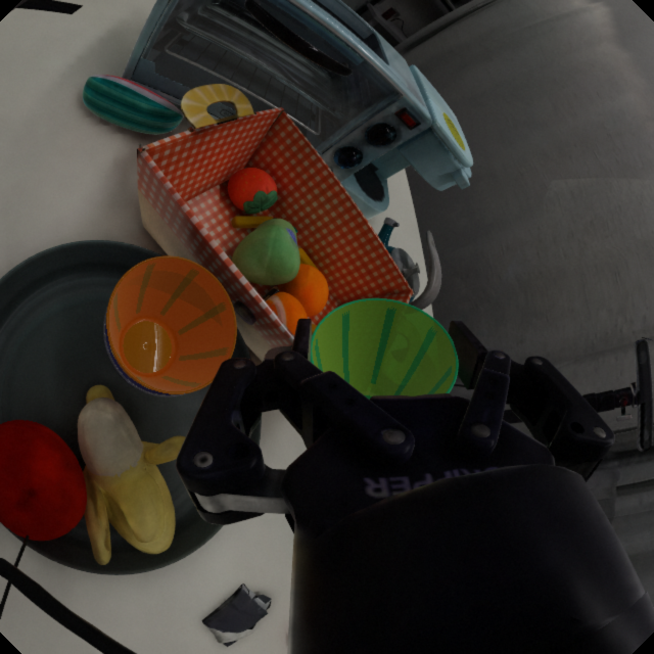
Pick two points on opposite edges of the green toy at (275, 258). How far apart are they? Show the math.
True size ≈ 6.1 cm
Endpoints: (252, 231), (293, 279)
Size in pixels = √((293 - 252)² + (279 - 231)²) = 63 px
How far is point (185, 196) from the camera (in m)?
0.26
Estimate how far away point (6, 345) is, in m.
0.14
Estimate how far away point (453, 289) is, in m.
1.02
